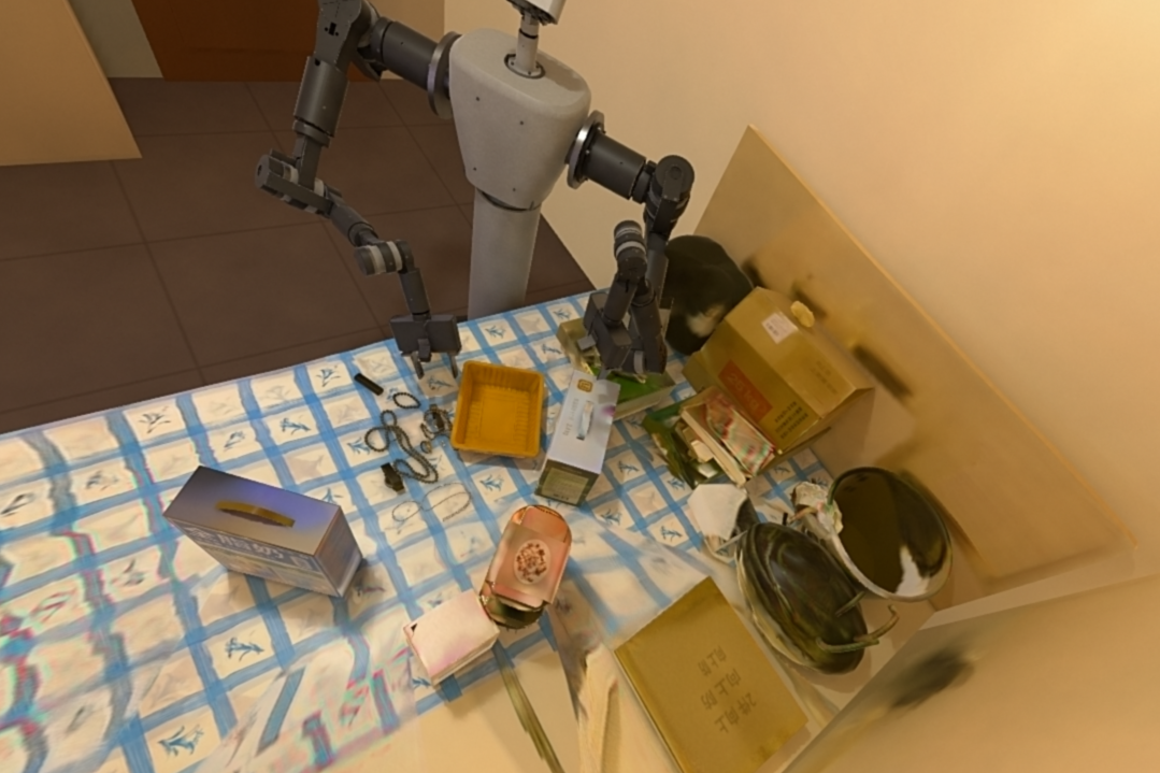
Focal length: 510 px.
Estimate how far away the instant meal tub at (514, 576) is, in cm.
101.5
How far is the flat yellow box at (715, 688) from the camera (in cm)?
120.5
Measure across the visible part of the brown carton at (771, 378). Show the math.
True span ≈ 48.0 cm
Edges: (722, 321), (821, 436)
Apparent span = √((821 - 722)² + (436 - 321)²) = 152 px
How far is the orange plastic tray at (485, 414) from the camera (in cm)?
130.2
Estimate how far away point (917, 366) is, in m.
1.350
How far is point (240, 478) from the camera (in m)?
0.862
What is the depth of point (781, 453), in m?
1.480
